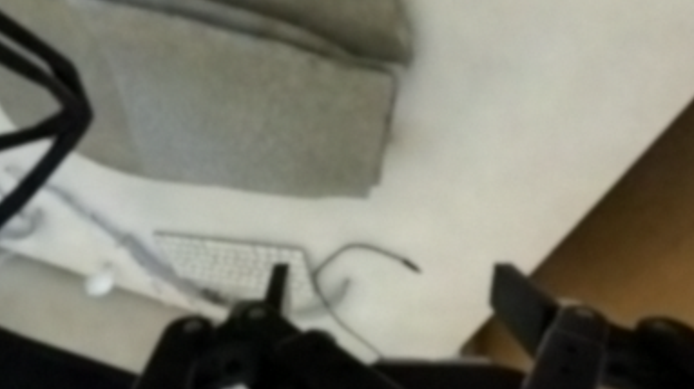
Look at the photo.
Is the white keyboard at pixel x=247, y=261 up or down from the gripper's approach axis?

down

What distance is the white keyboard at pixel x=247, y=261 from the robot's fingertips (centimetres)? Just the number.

43.1

